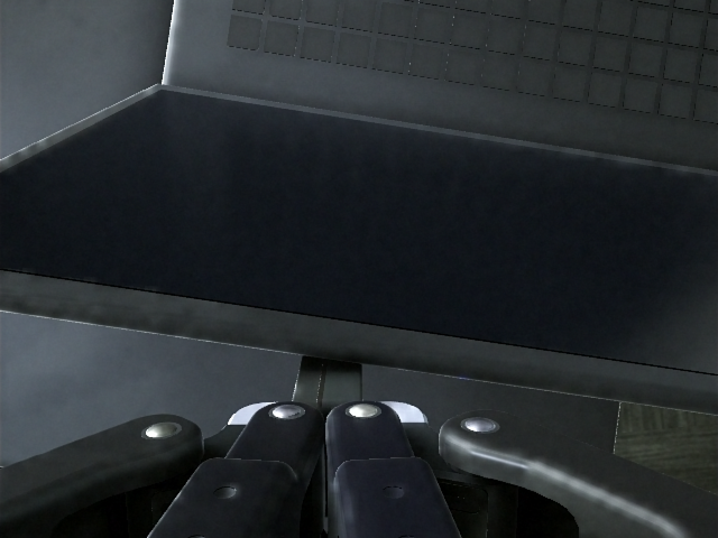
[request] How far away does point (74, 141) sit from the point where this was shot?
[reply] 8.1 inches
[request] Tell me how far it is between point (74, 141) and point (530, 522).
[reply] 7.2 inches
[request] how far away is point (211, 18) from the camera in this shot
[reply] 12.4 inches
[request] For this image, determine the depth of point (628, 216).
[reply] 8.7 inches
